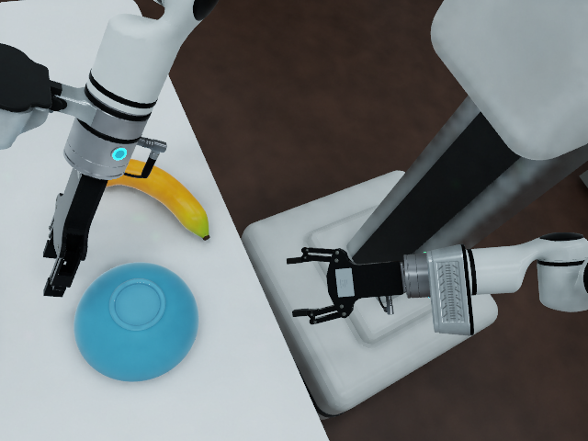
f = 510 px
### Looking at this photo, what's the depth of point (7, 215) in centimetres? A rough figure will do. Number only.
65

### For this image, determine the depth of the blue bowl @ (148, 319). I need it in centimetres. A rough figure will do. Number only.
57

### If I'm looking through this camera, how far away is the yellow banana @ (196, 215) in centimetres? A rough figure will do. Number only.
67

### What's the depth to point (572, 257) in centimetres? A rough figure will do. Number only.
58

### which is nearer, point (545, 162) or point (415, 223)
point (545, 162)

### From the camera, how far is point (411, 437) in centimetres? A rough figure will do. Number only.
140

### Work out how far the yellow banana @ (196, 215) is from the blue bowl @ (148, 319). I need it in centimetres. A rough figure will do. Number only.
16

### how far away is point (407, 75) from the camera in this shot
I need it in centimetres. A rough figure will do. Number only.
209

